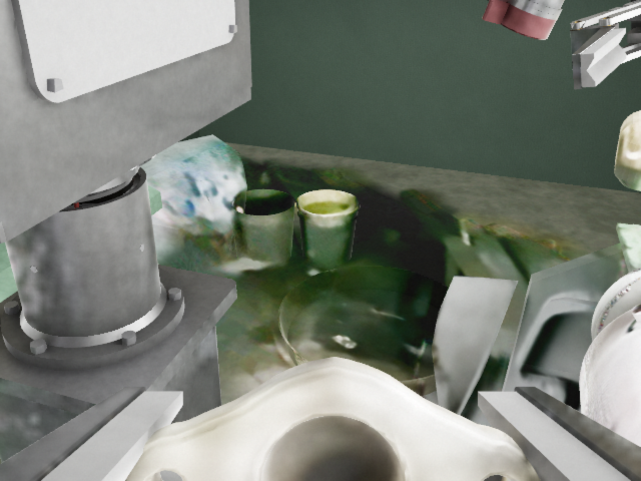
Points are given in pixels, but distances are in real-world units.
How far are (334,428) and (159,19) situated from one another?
1.002 feet

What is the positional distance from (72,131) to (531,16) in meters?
0.666

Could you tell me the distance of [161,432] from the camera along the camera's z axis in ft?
0.302

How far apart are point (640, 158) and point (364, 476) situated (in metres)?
1.231

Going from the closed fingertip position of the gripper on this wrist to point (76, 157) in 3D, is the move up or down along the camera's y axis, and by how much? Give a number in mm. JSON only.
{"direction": "up", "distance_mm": 81}

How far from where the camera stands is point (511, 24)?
0.782 meters

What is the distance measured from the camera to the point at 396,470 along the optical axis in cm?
9.4

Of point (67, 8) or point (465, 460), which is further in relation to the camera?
point (67, 8)

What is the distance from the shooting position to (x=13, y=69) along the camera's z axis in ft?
0.820

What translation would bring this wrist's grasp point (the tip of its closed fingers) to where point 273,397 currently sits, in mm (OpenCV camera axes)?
(-9, -15, -33)

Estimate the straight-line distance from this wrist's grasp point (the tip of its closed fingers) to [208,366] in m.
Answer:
0.409

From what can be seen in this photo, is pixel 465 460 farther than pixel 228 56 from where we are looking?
No

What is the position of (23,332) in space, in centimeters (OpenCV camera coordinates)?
(-21.7, 6.7, 42.7)

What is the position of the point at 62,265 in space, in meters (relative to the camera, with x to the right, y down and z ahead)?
(-0.170, 0.016, 0.386)

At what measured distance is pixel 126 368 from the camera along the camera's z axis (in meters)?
0.409

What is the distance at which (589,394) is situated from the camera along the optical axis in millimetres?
363

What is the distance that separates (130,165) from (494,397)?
0.925 ft

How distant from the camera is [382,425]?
8.8 cm

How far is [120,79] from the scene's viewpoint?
0.314m

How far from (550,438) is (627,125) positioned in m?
1.303

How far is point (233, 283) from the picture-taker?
510 millimetres

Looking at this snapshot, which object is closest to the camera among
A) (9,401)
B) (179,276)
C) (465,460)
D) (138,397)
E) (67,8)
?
(465,460)

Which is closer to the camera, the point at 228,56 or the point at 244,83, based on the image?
the point at 228,56

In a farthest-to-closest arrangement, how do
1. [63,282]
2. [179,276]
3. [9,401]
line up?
[179,276]
[9,401]
[63,282]

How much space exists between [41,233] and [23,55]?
15.1 cm

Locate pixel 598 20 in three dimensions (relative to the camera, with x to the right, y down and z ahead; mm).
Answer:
(187, -148, 394)

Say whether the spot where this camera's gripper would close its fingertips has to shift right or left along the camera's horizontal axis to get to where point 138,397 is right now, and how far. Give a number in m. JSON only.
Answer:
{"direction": "left", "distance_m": 0.036}
